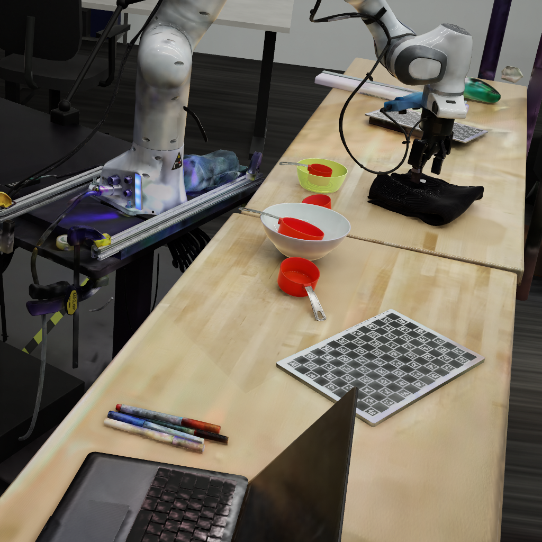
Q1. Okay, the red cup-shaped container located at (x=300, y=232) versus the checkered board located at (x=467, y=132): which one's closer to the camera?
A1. the red cup-shaped container

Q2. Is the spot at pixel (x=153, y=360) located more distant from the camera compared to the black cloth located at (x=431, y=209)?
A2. no

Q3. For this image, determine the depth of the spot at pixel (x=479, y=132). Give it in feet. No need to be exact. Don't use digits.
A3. nine feet

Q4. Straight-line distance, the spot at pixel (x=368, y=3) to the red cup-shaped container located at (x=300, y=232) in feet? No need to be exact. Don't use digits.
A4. two feet

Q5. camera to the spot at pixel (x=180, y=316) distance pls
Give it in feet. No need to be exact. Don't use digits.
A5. five feet

